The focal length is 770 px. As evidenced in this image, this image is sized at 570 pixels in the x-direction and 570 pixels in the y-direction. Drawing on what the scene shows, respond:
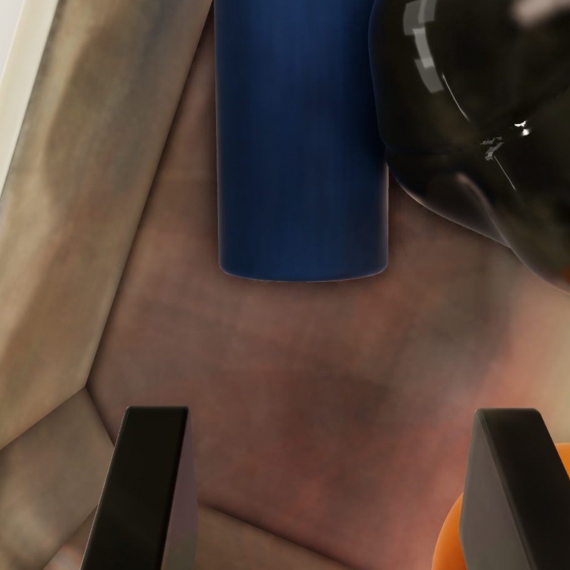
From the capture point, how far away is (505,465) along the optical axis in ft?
0.263

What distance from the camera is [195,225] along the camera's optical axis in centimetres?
14.8

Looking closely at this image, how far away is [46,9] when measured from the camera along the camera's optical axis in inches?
3.39

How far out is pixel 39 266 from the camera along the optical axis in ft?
0.360

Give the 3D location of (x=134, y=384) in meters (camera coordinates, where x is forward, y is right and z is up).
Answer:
(0.155, -0.030, -0.020)

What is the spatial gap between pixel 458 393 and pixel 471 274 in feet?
0.075

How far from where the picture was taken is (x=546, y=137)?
0.299 feet

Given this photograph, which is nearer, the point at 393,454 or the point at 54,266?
the point at 54,266

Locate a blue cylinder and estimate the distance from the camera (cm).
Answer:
(284, 27), 11.1 cm

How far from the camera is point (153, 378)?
0.155 m

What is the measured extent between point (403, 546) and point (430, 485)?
0.014 metres

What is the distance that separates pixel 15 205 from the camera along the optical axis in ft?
0.312

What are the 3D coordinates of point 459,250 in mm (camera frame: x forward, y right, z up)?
(142, 32, 6)

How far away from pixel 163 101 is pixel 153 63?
13 millimetres

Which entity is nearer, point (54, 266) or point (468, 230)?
point (54, 266)

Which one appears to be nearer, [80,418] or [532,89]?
[532,89]

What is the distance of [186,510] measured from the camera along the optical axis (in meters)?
0.087

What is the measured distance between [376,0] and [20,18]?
48mm
